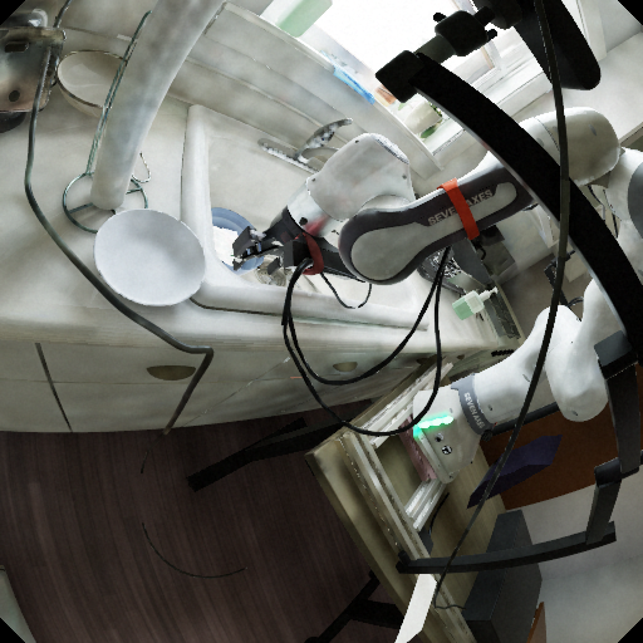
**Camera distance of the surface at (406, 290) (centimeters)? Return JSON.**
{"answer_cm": 77.6}

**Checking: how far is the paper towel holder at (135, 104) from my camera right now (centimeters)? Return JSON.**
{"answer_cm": 20.1}

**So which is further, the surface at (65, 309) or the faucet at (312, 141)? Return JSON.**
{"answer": "faucet at (312, 141)"}

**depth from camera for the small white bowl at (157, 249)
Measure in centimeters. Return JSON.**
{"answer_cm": 32.8}

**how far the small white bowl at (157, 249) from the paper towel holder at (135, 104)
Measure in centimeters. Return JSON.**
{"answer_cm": 17.8}

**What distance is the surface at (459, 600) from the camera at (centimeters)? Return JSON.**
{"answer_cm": 45.8}

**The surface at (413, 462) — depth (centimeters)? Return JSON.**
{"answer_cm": 59.1}

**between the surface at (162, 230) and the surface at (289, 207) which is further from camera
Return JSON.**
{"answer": "surface at (289, 207)"}

